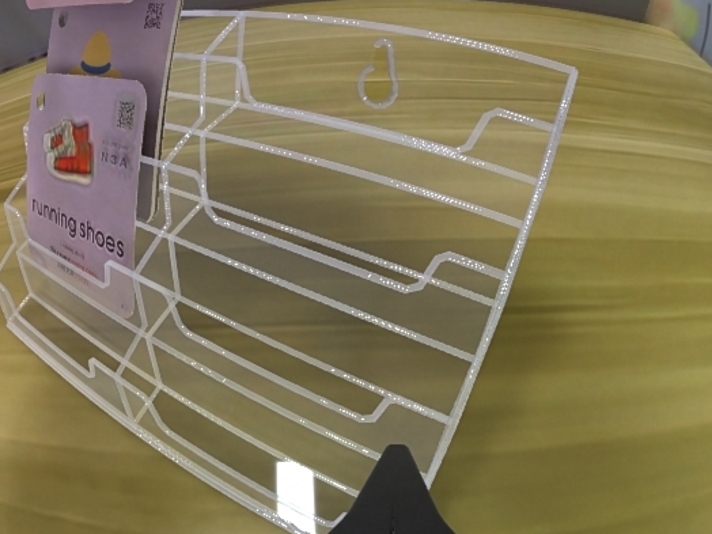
**Question:** Tell me the distance between the surface at (x=595, y=291) and the clear plastic card rack at pixel (x=273, y=328). No need to be exact.
**Answer:** The distance is about 0.12 m.

**Question:** Tell me the distance between the surface at (x=542, y=276) and the surface at (x=61, y=127). No need to be exact.
**Answer:** The distance is about 0.19 m.

**Question:** Tell me the distance between the surface at (x=3, y=366) and the surface at (x=30, y=487). No need to be exact.
**Answer:** The distance is about 0.06 m.

**Question:** Tell me the distance between the surface at (x=105, y=30) and the surface at (x=515, y=294). No need to be exact.
**Answer:** The distance is about 0.18 m.

**Question:** If you measured from the camera, would the clear plastic card rack at pixel (x=273, y=328) or the surface at (x=515, y=294) be closer?
**Answer:** It looks like the clear plastic card rack at pixel (x=273, y=328) is nearer.

**Question:** Let me know the depth of the surface at (x=30, y=487). No need to be exact.
**Answer:** Estimated at 0.13 m.

**Question:** How much distance separates the camera from the surface at (x=595, y=291)? No need to be exact.
**Answer:** Estimated at 0.17 m.

